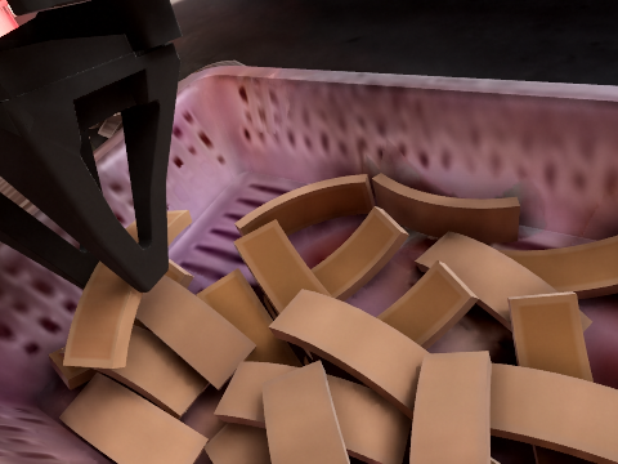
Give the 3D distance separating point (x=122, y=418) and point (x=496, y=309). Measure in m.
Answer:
~0.142 m.
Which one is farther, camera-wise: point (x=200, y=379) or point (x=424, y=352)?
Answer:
Point (x=200, y=379).
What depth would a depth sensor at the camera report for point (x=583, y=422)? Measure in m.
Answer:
~0.126 m.
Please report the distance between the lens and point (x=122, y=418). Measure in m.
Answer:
~0.177 m.
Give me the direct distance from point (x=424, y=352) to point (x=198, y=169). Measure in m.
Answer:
~0.164 m.
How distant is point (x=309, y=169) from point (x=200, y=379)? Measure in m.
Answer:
~0.120 m.
